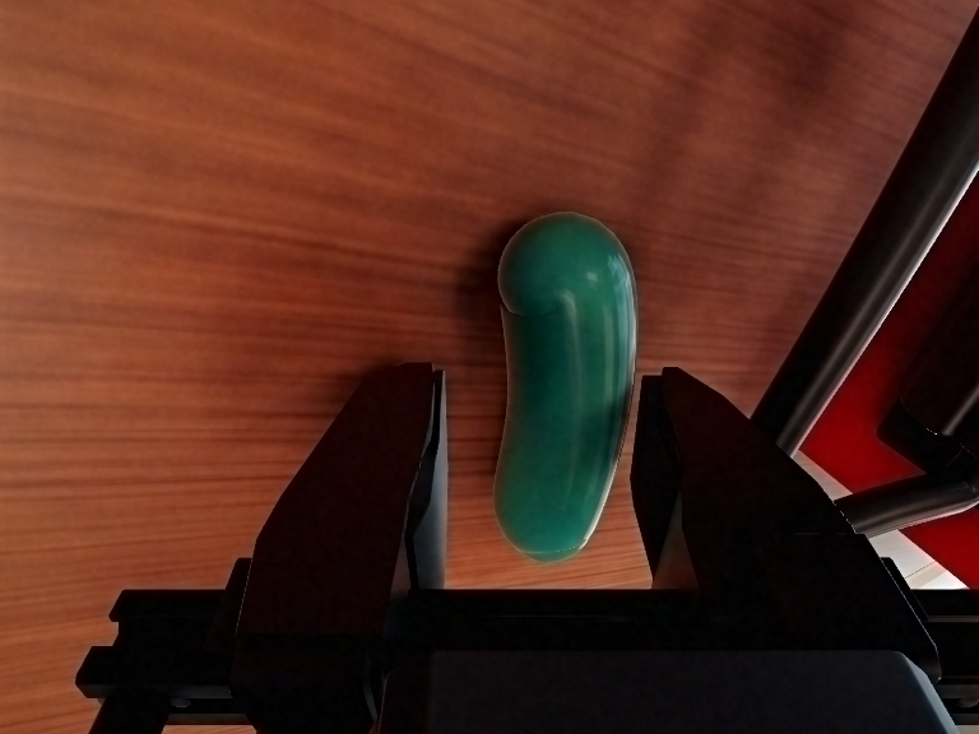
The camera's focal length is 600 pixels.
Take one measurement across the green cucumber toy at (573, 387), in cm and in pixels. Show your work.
Physical size ~ 2.0 cm
Edge pixels: (507, 386), (633, 389)
Apparent size = sqrt((633 - 507)**2 + (389 - 386)**2) = 126 px
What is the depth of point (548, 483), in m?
0.103
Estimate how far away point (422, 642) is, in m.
0.066
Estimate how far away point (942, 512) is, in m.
0.111
